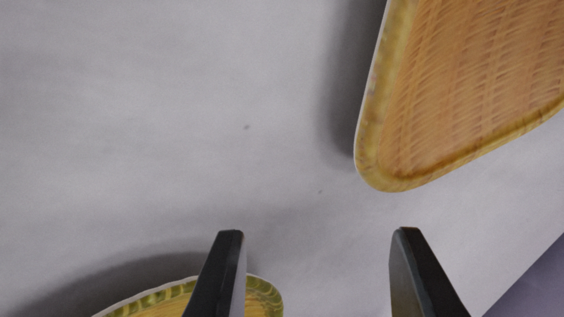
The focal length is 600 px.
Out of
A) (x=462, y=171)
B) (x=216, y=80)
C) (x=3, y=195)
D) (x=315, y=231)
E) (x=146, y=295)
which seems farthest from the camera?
(x=462, y=171)

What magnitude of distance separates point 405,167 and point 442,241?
0.210 m

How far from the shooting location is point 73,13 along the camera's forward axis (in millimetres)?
170

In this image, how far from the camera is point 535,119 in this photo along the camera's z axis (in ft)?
1.186

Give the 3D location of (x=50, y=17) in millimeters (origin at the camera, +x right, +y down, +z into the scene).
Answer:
(-65, -39, 167)

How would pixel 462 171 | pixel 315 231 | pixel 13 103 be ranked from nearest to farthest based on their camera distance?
pixel 13 103
pixel 315 231
pixel 462 171

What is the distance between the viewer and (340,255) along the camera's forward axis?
1.304 feet

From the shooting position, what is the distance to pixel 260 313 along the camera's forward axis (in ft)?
1.108

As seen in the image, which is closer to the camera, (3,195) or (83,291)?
(3,195)

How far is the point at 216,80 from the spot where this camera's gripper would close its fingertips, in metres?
0.100

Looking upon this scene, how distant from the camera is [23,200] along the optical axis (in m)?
0.207

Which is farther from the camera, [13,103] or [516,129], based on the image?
[516,129]

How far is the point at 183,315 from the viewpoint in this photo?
11.2 cm

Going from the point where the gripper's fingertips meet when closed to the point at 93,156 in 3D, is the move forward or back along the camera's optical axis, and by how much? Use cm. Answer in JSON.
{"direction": "forward", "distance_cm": 6.6}

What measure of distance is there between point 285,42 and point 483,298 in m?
0.615

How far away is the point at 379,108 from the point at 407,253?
13.0cm

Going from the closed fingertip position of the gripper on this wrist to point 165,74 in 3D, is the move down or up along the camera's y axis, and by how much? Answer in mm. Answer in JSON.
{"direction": "up", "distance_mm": 56}

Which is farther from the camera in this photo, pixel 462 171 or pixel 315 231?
pixel 462 171

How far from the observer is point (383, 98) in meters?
0.245

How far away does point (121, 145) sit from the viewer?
0.708ft

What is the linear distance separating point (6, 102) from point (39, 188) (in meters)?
0.041

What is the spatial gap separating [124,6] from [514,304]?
2.630 ft

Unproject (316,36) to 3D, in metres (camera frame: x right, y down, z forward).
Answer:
(0.014, -0.048, 0.236)

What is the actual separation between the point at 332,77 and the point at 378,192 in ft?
0.410

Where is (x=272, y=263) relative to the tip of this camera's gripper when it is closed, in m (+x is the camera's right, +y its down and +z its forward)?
(-0.014, 0.034, 0.203)

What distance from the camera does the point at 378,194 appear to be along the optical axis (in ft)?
1.204

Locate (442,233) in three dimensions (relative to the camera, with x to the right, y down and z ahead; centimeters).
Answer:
(13.0, 6.1, 48.6)
